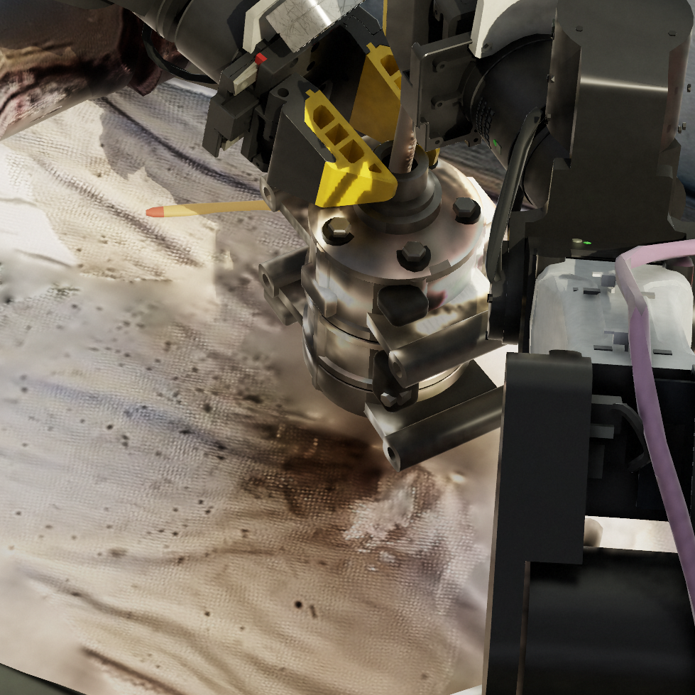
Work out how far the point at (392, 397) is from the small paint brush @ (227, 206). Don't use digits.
twenty-two centimetres
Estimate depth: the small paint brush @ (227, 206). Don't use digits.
one hundred seventy centimetres
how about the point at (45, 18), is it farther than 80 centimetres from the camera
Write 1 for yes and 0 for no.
1
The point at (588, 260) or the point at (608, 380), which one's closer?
the point at (608, 380)
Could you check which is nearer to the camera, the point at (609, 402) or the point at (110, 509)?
the point at (609, 402)
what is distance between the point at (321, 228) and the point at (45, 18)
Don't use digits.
twenty-eight centimetres
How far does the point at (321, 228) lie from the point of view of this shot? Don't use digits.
one hundred fifty centimetres
